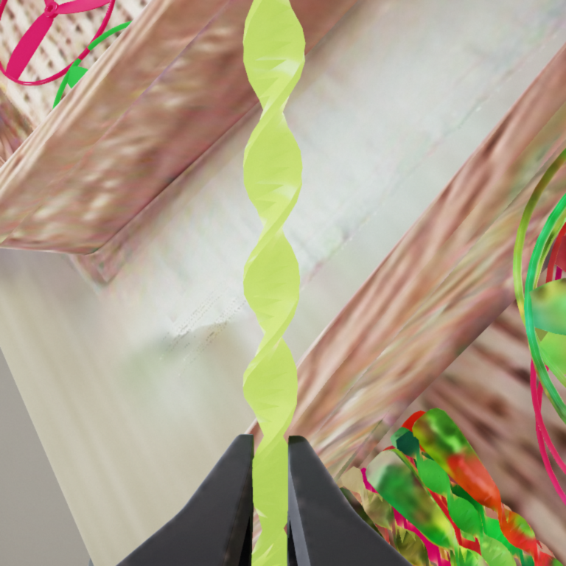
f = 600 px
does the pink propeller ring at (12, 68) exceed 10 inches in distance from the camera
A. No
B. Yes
B
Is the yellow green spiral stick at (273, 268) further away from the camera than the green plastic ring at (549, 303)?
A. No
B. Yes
A
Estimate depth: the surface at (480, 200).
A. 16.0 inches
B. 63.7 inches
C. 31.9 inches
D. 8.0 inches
D
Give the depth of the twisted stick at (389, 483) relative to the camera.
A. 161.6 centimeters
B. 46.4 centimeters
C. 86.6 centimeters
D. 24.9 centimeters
D
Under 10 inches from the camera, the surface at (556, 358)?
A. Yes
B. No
A
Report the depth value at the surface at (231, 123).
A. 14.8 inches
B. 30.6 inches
A
